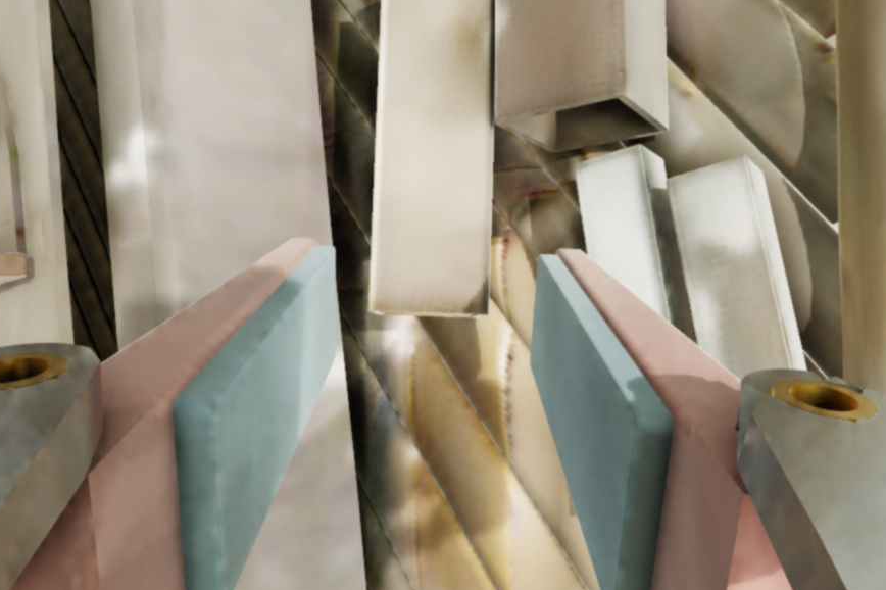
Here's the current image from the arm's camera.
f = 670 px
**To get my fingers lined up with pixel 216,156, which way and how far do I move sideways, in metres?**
About 0.045 metres left, I think.

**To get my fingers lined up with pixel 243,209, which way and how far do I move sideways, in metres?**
About 0.041 metres left, I think.

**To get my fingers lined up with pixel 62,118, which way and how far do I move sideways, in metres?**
About 0.167 metres left, I think.

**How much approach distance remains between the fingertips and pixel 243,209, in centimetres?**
Around 3.6 centimetres to go.

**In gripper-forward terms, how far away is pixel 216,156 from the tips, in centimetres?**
Approximately 3.5 centimetres.

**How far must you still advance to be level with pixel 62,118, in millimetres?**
202 millimetres ahead.

